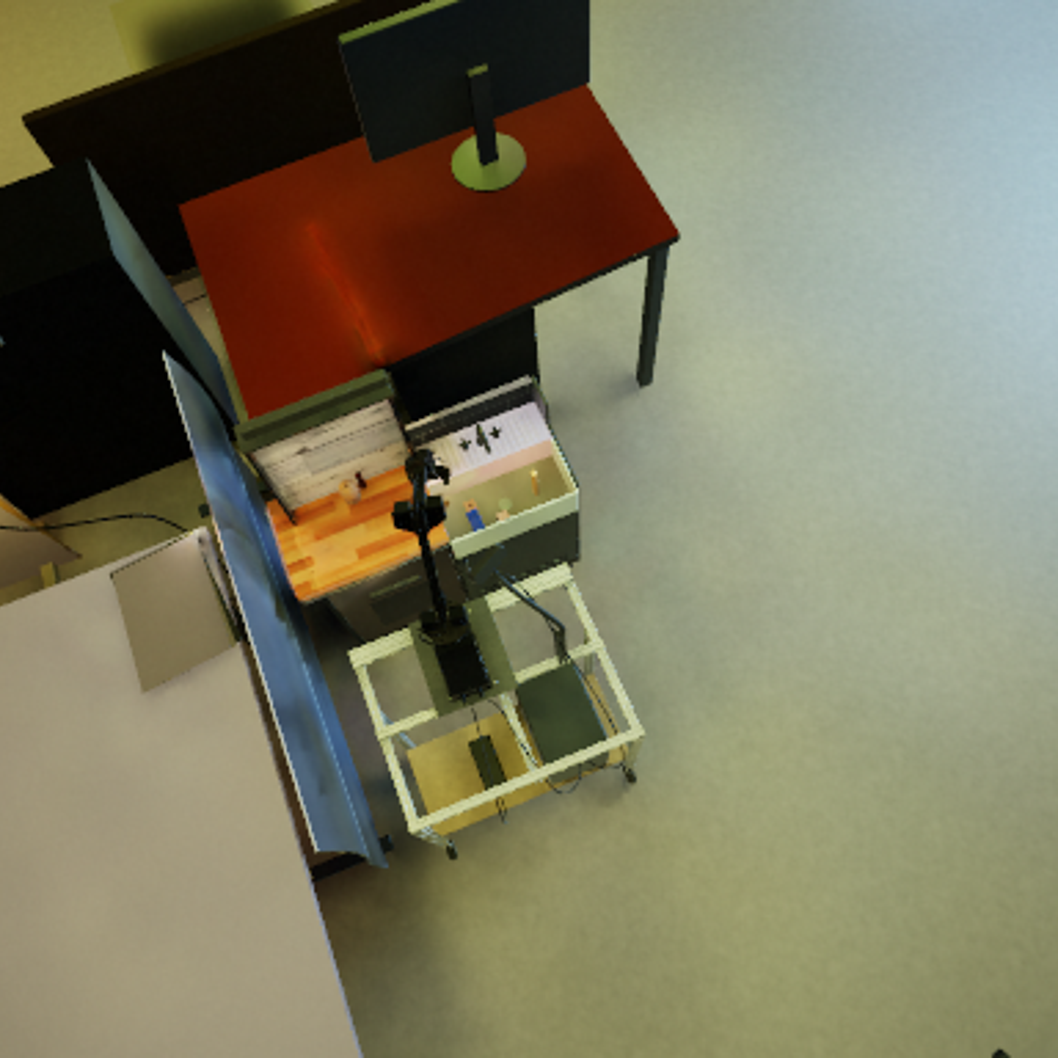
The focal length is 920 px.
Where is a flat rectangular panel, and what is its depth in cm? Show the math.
Pixel: (158, 590)
Edges: (127, 630), (219, 588)
Size in the image = √((219 - 127)² + (630 - 588)²) = 101 px
Real size ≈ 22.2 cm
Depth = focal length · real size / size in the image = 920 · 22.2 / 101 = 202.2 cm
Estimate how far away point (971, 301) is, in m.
2.976
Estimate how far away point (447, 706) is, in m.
2.015
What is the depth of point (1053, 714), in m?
2.463
